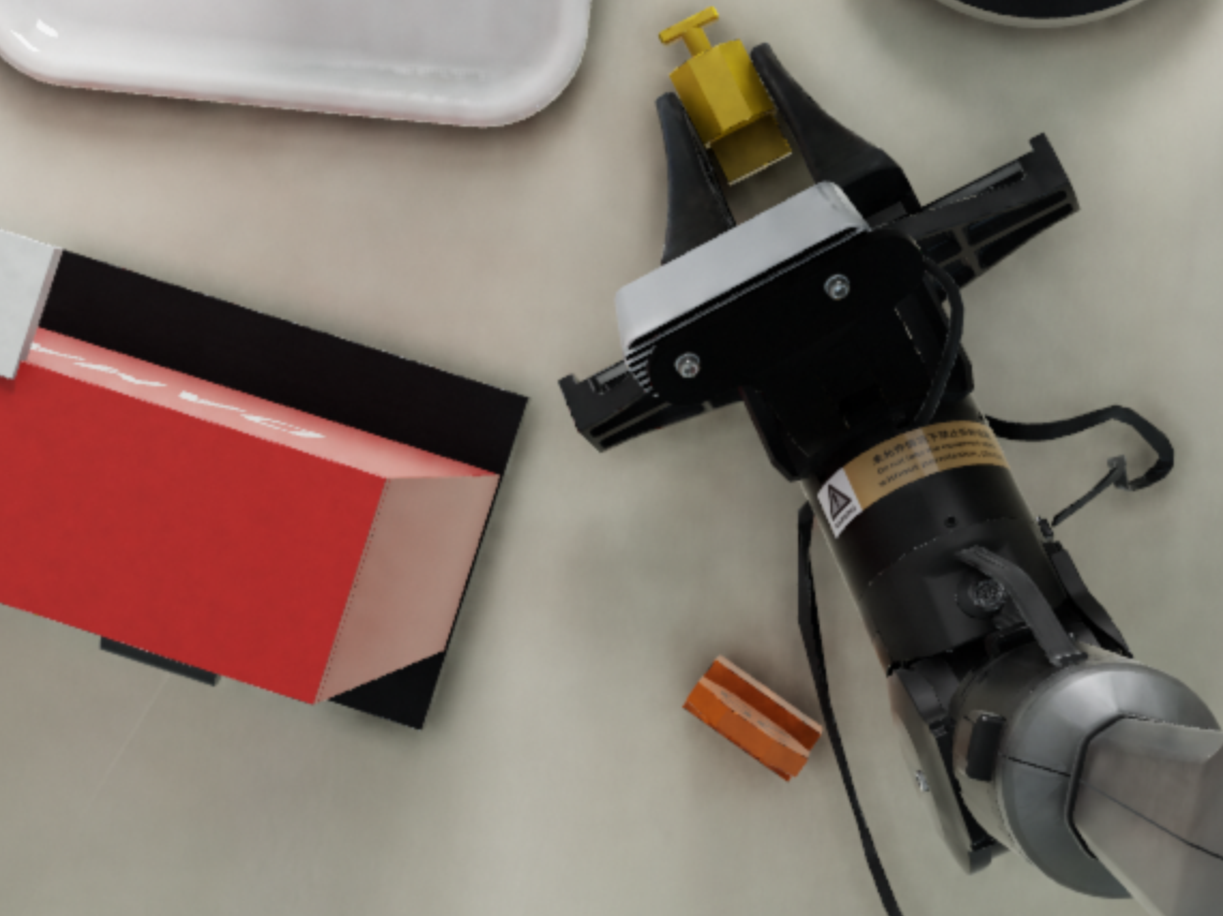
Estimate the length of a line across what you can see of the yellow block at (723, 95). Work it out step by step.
Real span ≈ 5.3 cm
Edges: (685, 19), (760, 169)
Apparent span = √((760 − 685)² + (169 − 19)²) = 168 px
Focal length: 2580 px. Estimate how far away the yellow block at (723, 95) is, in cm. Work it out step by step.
Depth = focal length × real span ÷ apparent span = 2580 × 5.3 ÷ 168 = 81.4 cm
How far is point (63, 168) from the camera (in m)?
0.830
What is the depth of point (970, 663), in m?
0.693
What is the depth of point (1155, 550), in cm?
81.2
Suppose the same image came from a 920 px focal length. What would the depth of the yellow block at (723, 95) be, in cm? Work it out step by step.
Depth = focal length × real span ÷ apparent span = 920 × 5.3 ÷ 168 = 29.0 cm
